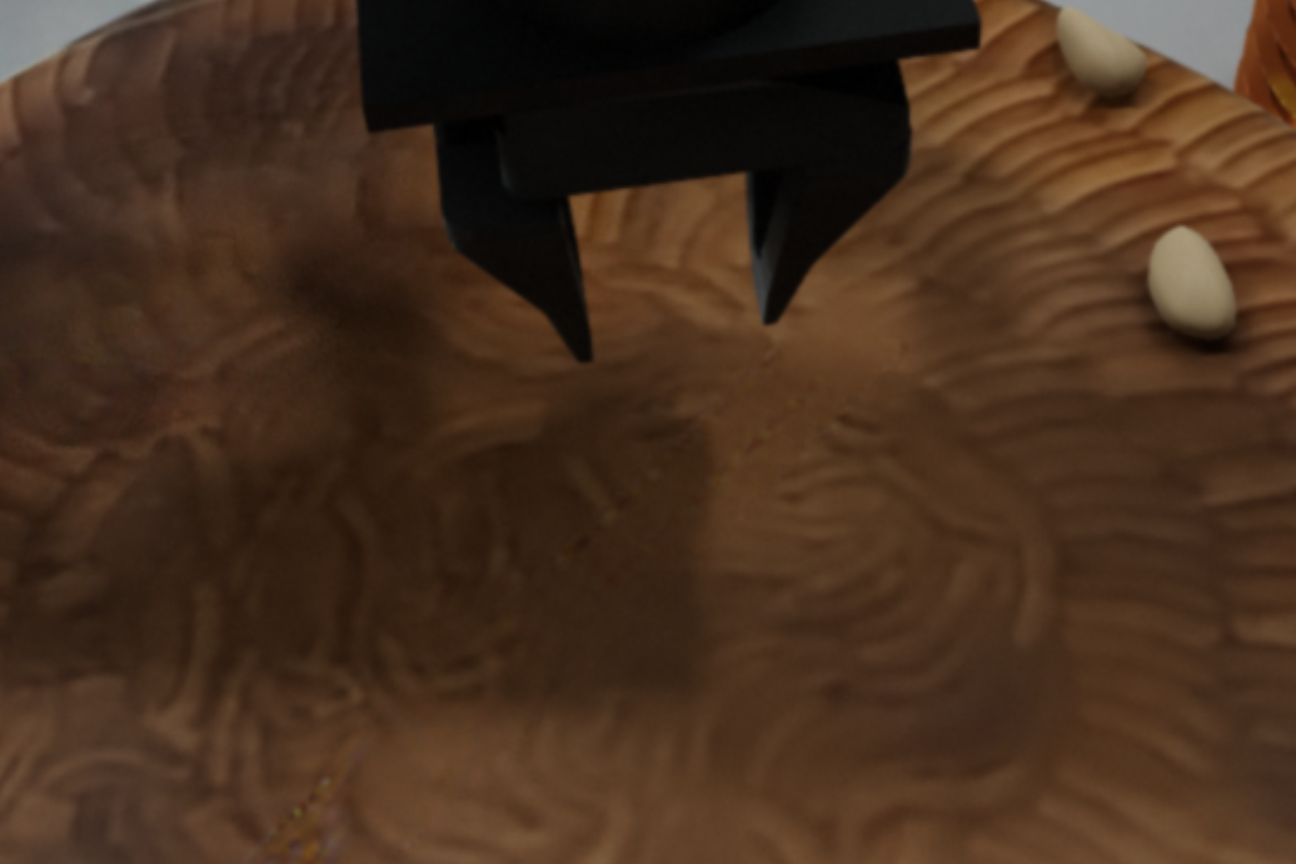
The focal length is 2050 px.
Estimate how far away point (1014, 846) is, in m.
0.388
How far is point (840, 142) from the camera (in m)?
0.353
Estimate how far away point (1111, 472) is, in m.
0.443
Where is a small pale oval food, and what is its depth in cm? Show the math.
Pixel: (1177, 257)
Opposite edges: (1155, 304), (1225, 269)
Apparent span = sqrt((1225 - 1155)^2 + (304 - 269)^2) = 78 px
Real span ≈ 1.7 cm
Distance = focal length * real span / apparent span = 2050 * 1.7 / 78 = 44.7 cm
